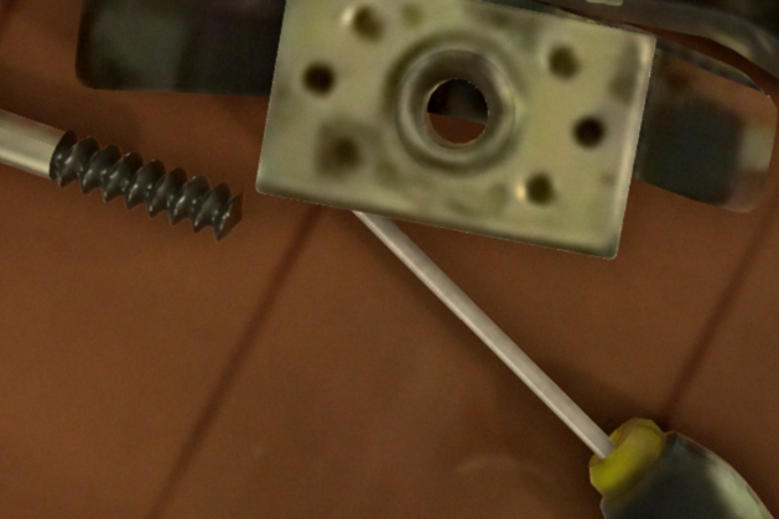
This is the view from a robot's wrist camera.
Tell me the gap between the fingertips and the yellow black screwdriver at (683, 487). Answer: Roughly 9.9 centimetres.
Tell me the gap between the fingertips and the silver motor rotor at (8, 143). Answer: Roughly 10.0 centimetres.
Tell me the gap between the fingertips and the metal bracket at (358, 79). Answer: Roughly 6.4 centimetres.
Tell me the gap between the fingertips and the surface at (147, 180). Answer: Roughly 9.0 centimetres.
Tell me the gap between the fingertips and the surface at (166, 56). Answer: Roughly 8.2 centimetres.
